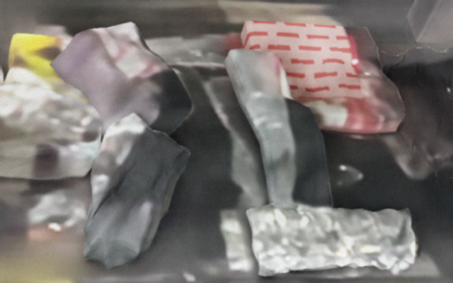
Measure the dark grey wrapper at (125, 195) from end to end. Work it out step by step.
Actual span ≈ 13.0 cm
Edge pixels: (97, 260), (154, 130)
Apparent span = √((154 - 97)² + (260 - 130)²) = 142 px
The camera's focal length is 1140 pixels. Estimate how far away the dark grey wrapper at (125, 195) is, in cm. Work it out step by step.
Depth = focal length × actual span / apparent span = 1140 × 13.0 / 142 = 104.4 cm
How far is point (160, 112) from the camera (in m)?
1.02
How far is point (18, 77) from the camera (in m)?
1.05
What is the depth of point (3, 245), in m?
0.97
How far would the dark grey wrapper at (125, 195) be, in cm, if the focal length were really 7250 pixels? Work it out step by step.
Depth = focal length × actual span / apparent span = 7250 × 13.0 / 142 = 663.7 cm
